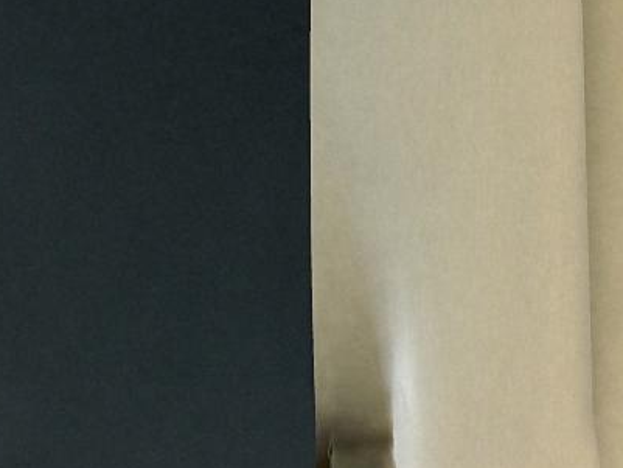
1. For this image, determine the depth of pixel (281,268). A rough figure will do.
10 in.
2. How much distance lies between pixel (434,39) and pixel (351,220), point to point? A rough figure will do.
2 in.
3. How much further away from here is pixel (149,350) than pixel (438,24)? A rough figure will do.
4 in.
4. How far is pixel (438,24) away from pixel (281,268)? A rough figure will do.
4 in.
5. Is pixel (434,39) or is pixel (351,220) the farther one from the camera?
Pixel (434,39).
